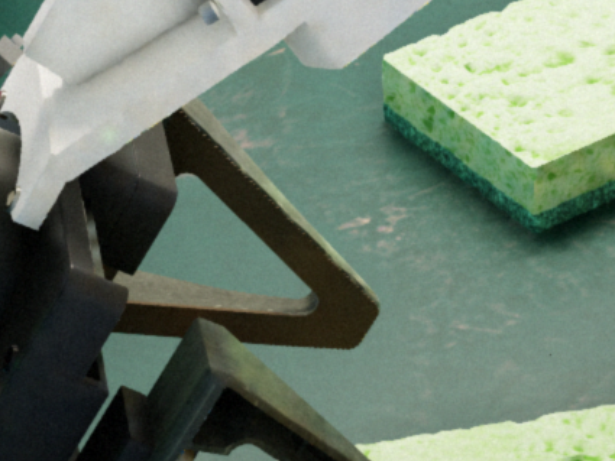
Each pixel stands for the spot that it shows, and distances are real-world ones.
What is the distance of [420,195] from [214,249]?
57 mm

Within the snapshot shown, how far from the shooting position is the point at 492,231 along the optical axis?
870 millimetres

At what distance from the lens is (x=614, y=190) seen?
34.52 inches

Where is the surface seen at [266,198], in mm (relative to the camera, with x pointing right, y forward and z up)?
(-9, 733, 7)

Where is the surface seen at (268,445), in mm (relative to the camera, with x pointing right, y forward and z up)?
(-7, 640, -41)

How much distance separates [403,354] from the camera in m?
0.830

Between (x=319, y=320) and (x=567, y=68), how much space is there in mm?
171

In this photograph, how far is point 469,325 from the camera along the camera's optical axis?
0.838 meters

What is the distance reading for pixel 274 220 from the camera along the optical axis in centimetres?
73.6

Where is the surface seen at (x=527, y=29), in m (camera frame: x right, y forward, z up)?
(0.060, 0.912, 0.055)

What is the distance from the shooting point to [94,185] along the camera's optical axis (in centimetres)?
67.0

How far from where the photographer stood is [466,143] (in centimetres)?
88.2

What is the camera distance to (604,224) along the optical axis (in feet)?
2.854

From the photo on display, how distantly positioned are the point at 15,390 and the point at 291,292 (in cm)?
22.5

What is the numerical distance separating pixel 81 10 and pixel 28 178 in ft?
0.112

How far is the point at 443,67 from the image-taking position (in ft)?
2.950
